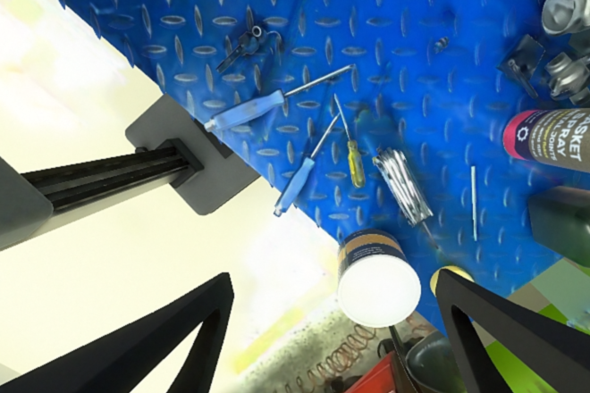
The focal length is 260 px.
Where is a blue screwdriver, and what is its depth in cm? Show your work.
Location: (257, 107)
Edge pixels: (204, 127), (352, 68)
Size in pixels = sqrt((352 - 204)**2 + (127 - 68)**2) = 159 px
Actual size ~ 20.0 cm
Depth = focal length * actual size / size in pixels = 260 * 20.0 / 159 = 32.7 cm
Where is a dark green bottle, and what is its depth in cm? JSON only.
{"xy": [587, 232], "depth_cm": 30.1}
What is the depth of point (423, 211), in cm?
36.9
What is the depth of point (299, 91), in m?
0.332
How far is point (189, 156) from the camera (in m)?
1.053
